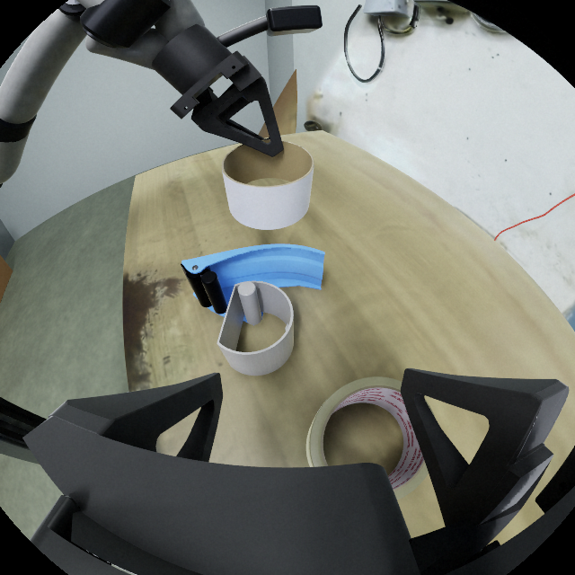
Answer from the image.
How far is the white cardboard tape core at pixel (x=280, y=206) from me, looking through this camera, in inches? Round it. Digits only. 8
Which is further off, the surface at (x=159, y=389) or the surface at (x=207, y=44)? surface at (x=207, y=44)
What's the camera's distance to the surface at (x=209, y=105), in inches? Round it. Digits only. 6
